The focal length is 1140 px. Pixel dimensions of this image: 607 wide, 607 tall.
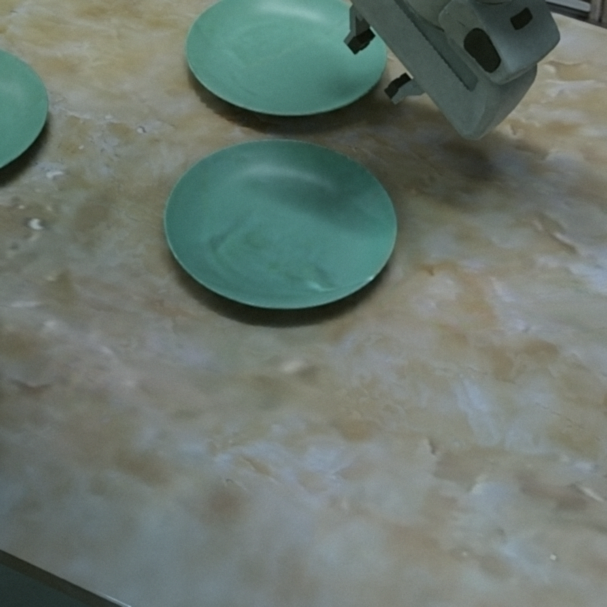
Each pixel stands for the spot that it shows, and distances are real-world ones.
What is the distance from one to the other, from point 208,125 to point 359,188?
0.149m

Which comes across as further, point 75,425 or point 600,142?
point 600,142

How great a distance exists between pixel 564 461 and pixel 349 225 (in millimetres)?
249

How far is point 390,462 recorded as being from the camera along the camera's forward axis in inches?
29.73

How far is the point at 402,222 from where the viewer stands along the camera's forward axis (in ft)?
2.943

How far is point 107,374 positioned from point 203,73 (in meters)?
0.315

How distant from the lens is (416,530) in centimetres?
72.4

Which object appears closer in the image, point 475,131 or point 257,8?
point 475,131

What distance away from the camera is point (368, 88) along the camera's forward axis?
96.5 centimetres

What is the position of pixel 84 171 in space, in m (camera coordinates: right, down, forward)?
(-0.176, -0.106, 0.913)

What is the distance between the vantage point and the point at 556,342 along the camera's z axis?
2.717ft

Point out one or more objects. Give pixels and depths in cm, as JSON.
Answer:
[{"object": "green plate", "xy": [274, 214], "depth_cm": 88.9}]

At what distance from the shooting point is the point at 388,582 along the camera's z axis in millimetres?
700

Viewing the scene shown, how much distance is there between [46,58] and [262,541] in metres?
0.505

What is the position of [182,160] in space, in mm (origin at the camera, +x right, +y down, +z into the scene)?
(-99, -116, 928)

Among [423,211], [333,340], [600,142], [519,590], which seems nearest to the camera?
[519,590]

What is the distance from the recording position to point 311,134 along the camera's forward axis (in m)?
0.956

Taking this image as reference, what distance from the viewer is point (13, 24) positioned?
3.372 ft
